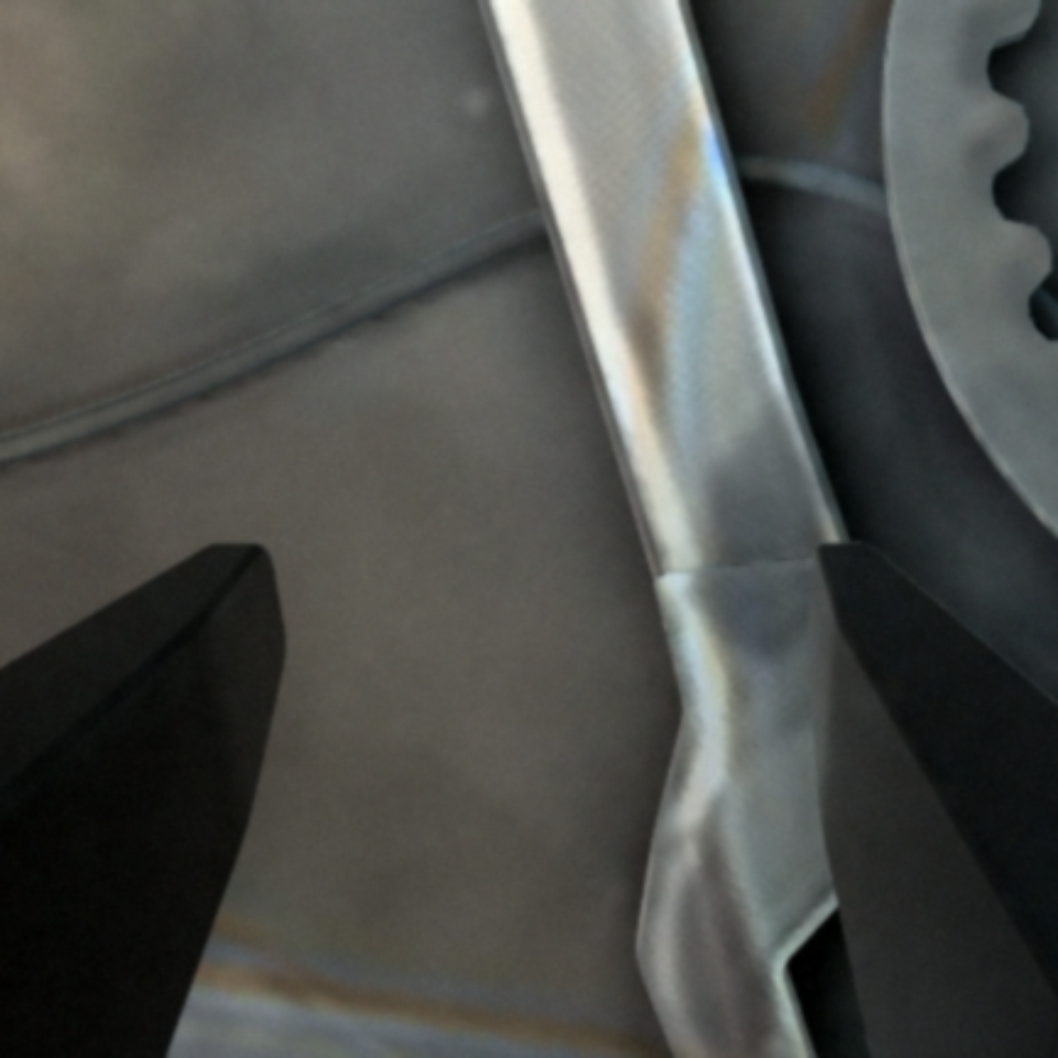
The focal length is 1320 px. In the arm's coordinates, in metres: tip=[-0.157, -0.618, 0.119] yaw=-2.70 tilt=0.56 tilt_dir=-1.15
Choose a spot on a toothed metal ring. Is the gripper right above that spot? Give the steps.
Toothed metal ring: pixel (944, 40)
Going straight down, the gripper lands at: (572, 589)
Error right in the picture ≈ 0.037 m
Error up in the picture ≈ 0.054 m
Picture right, in the arm's axes = (cos(yaw), sin(yaw)) = (cos(-2.70), sin(-2.70)) = (-0.904, -0.427)
Picture up, in the arm's axes = (-sin(yaw), cos(yaw)) = (0.427, -0.904)
Move = error right * picture right + error up * picture up = 0.037 * (-0.904, -0.427) + 0.054 * (0.427, -0.904) = (-0.010, -0.065) m
Goal = tip + move = (-0.157, -0.618) + (-0.010, -0.065) = (-0.167, -0.683) m
Length of the move = sqrt((-0.010)^2 + (-0.065)^2) = 0.066 m
Lined up (within 0.02 m)? 0.066 >= 0.02, so no
